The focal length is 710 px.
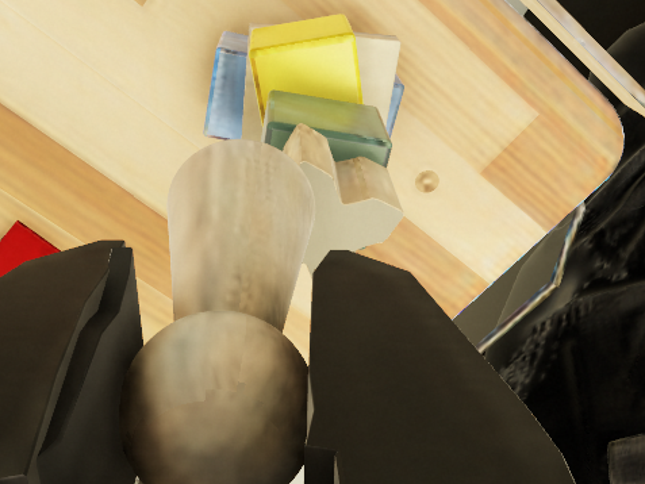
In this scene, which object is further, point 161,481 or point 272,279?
point 272,279

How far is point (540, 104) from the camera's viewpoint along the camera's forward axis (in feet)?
0.871

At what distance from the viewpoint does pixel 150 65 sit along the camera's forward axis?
25.1 centimetres

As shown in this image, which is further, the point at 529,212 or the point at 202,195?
the point at 529,212

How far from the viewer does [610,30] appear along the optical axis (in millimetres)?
604

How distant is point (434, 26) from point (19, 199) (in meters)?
0.167

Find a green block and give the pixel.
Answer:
[287,111]

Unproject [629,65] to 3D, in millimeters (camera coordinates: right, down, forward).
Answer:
(210, -121, 506)

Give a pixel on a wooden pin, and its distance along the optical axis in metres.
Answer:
(242, 442), 0.061 metres

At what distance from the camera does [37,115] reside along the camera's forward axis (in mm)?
256

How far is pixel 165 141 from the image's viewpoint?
264 millimetres

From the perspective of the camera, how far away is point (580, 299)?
41.4cm

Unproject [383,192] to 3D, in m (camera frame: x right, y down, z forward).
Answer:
(0.013, -0.010, 0.151)

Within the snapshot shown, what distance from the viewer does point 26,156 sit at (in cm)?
26.3

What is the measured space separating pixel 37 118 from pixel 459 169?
15.8 centimetres

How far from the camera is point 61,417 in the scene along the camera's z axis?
50 mm

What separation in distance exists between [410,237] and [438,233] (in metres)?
0.011

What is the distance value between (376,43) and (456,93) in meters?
0.058

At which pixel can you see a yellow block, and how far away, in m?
(303,62), 0.187 m

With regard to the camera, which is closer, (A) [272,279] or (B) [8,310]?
(B) [8,310]
